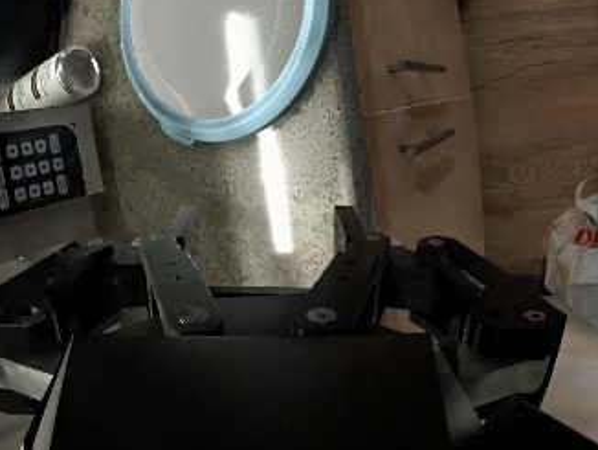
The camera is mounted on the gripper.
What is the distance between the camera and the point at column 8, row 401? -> 9.5cm
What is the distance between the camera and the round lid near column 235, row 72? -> 34.6cm
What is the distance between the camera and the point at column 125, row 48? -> 39.8cm
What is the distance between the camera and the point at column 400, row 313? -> 52.9cm
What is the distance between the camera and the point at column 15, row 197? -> 35.8cm
